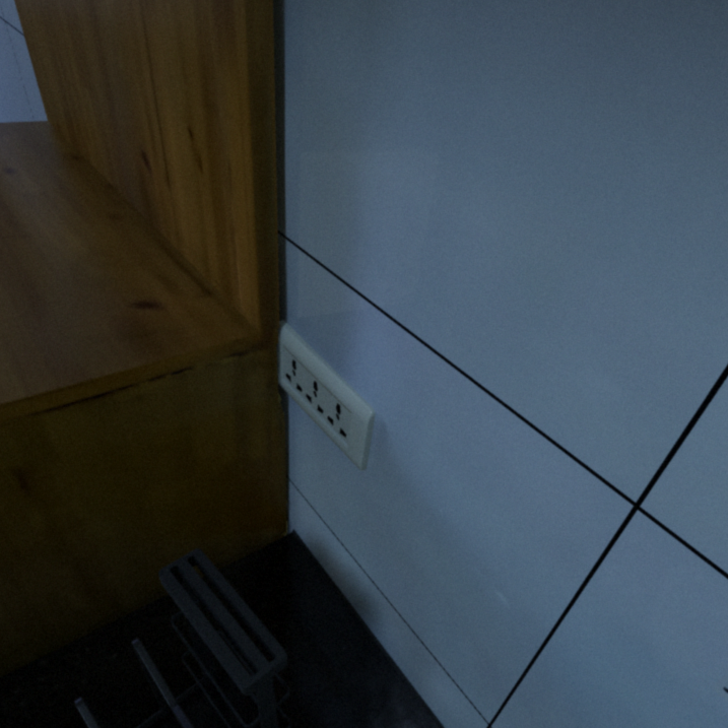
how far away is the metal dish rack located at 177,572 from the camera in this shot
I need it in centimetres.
40.1

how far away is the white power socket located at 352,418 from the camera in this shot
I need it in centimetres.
45.3

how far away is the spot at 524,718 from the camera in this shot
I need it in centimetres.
37.7

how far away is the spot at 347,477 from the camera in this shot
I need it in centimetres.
51.2

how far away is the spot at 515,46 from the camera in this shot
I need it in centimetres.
25.4

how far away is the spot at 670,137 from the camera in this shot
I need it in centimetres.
20.8

